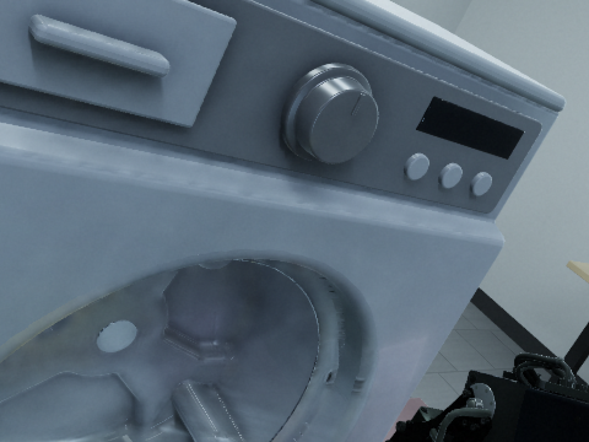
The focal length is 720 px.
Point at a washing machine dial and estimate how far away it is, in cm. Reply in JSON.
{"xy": [314, 119], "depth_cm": 31.4}
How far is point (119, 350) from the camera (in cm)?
46.7
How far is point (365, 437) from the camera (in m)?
0.504
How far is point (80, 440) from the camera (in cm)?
51.1
